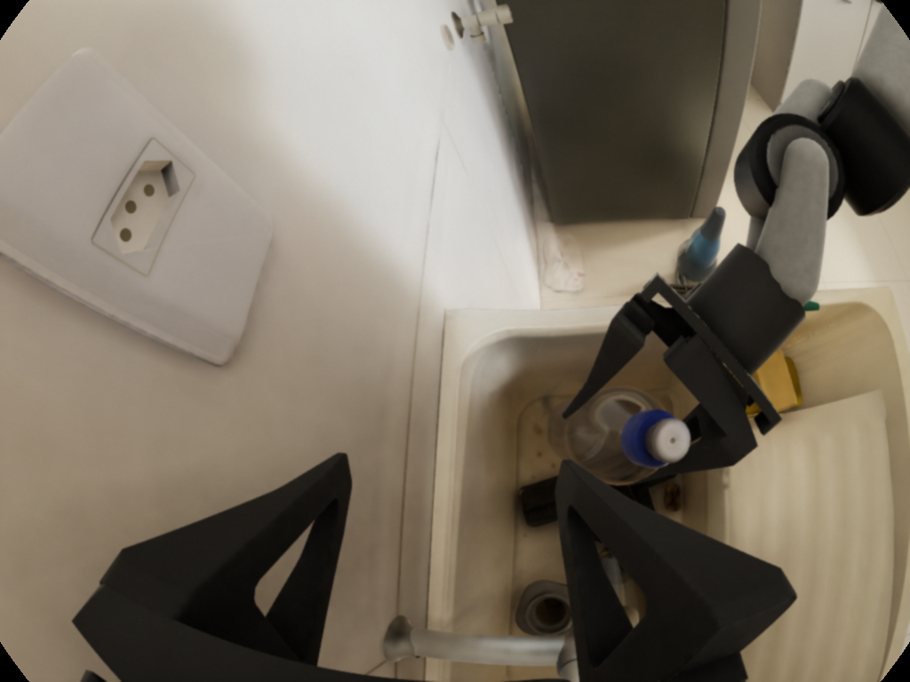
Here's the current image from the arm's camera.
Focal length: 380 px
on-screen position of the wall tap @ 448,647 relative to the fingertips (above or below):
below
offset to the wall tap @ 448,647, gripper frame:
0.4 cm to the left, 18.3 cm down, 1.4 cm forward
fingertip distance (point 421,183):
28.6 cm
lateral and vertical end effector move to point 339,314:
6.5 cm to the left, 1.8 cm up
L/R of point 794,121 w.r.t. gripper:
right
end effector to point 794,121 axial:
5.3 cm
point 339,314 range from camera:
20.2 cm
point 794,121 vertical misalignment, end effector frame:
13.9 cm up
